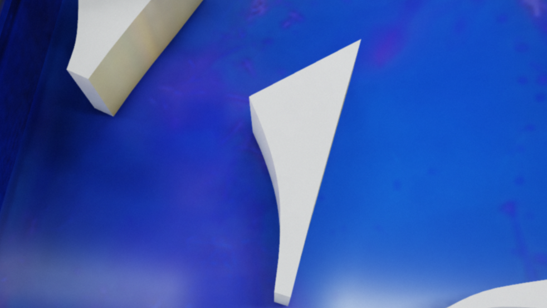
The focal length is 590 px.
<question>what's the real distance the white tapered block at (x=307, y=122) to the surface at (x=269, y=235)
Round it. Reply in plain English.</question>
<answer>Going straight from the white tapered block at (x=307, y=122) to the surface at (x=269, y=235) covers 6 inches.</answer>
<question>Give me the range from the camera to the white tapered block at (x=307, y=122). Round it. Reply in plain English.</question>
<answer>The camera sees the white tapered block at (x=307, y=122) at a depth of 25 inches.</answer>
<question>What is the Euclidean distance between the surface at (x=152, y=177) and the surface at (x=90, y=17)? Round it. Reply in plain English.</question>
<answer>Measured point to point, the surface at (x=152, y=177) and the surface at (x=90, y=17) are 8 inches apart.</answer>
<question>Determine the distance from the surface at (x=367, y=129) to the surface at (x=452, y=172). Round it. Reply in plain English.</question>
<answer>The distance from the surface at (x=367, y=129) to the surface at (x=452, y=172) is 5 inches.</answer>
